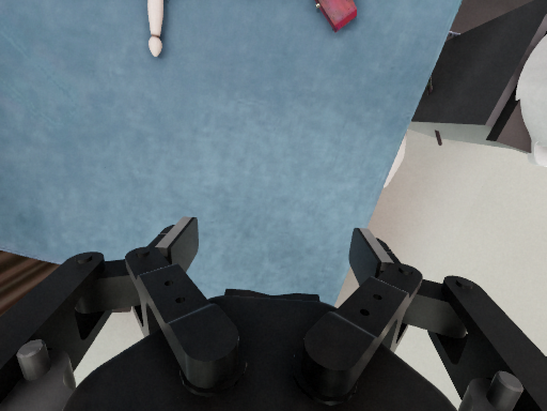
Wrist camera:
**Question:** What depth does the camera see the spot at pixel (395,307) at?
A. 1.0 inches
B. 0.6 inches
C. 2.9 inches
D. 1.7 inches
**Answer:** C

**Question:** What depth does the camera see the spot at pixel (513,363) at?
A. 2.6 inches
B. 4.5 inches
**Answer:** A

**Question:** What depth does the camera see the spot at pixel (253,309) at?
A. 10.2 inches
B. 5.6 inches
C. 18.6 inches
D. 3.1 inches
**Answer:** D

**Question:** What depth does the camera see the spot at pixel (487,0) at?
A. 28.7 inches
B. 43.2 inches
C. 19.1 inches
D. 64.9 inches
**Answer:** A

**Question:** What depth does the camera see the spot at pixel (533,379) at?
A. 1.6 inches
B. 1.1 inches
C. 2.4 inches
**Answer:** C

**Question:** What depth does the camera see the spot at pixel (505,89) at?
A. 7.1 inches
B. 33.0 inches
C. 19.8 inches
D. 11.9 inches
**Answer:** D

